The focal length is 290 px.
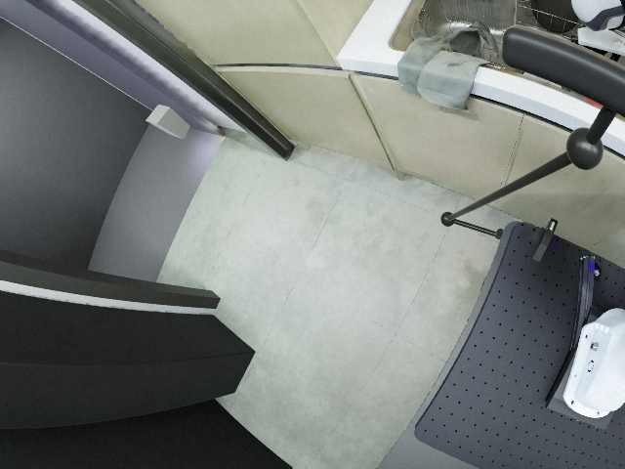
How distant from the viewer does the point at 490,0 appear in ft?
1.912

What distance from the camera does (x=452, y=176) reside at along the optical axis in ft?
3.450

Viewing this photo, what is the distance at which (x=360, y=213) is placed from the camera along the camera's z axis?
1.479 meters

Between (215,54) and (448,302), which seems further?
(448,302)

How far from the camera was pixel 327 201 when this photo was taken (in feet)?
5.183

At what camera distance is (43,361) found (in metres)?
0.561

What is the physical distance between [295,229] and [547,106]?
4.442ft

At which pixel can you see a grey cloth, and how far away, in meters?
(455, 86), 0.549 meters

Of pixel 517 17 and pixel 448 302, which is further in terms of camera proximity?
pixel 448 302

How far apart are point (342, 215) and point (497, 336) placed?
110.4cm

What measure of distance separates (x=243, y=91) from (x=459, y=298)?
1361 millimetres

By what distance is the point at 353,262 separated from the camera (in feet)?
4.710

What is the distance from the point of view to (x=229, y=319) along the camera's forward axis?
168.4 cm

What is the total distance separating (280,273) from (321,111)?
2.928ft

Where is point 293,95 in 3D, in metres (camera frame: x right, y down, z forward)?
(-0.074, -0.542, 1.049)

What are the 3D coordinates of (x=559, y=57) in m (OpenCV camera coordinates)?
(0.150, -0.108, 0.109)

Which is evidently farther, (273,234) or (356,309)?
(273,234)

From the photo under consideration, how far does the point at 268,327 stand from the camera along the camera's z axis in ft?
5.098
